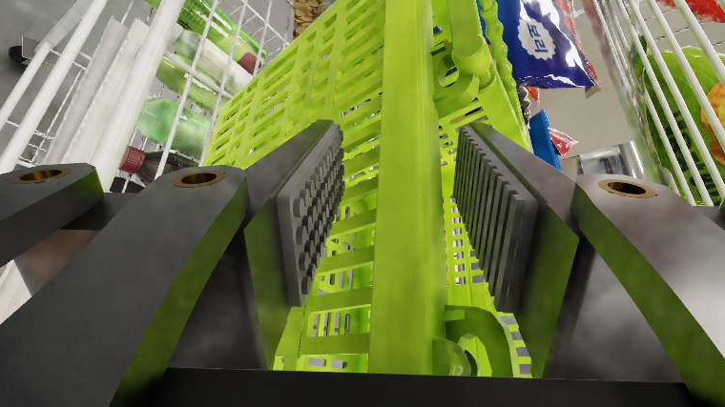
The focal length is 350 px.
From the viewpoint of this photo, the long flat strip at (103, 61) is 19 inches away.
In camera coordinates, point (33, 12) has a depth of 30 inches.
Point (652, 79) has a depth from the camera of 7 inches.
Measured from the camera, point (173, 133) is 9 inches away.
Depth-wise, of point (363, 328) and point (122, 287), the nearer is point (122, 287).
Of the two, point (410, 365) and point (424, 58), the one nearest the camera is point (410, 365).
